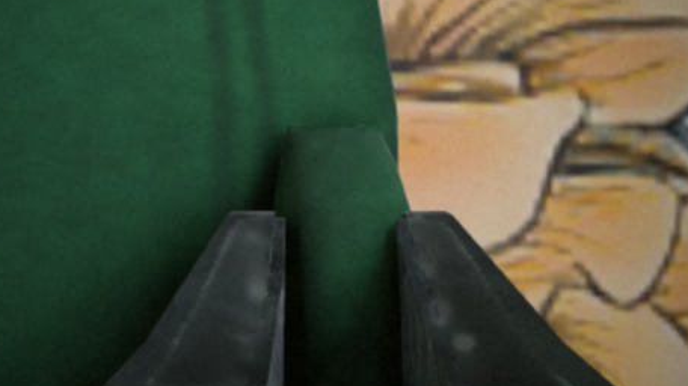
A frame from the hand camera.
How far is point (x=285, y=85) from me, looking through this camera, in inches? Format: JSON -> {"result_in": 4.5}
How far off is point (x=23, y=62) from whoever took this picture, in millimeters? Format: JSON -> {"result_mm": 103}
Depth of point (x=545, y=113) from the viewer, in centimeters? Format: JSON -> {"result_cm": 32.5}
